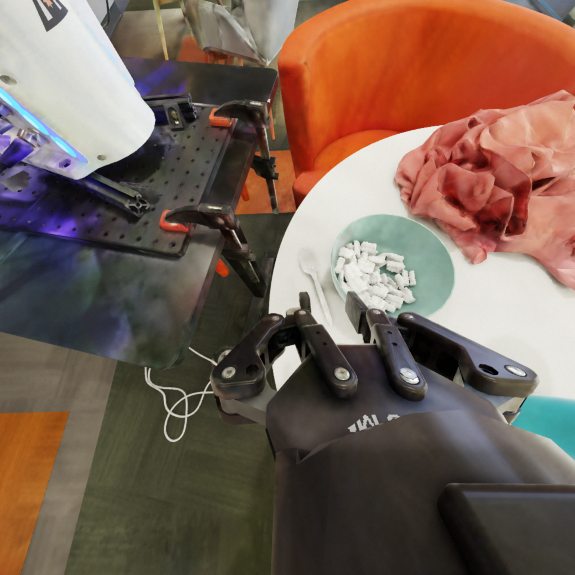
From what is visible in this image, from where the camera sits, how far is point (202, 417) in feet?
2.976

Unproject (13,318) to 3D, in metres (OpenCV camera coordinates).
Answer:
(-0.358, 0.041, 0.236)

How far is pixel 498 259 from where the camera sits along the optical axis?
0.329 meters

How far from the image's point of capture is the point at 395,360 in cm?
7.6

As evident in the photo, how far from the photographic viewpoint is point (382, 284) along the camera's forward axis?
0.976 ft

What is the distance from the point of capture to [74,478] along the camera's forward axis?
846 millimetres

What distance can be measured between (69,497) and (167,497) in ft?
1.484

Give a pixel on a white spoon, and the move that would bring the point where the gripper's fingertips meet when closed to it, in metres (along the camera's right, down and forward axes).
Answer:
(310, 259), offset (0.005, -0.063, 0.164)

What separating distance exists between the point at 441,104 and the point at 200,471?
76.10 inches

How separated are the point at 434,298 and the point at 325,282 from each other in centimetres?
15.9

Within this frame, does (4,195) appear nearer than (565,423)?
No

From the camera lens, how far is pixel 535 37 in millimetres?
549

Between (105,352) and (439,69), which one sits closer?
(105,352)

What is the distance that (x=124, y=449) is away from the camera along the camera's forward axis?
34.44 inches

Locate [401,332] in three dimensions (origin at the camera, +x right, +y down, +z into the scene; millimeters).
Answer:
(73, 29, 116)

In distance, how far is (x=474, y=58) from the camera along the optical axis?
2.125 feet

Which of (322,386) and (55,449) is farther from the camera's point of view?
(55,449)

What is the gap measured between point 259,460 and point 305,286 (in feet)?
3.223
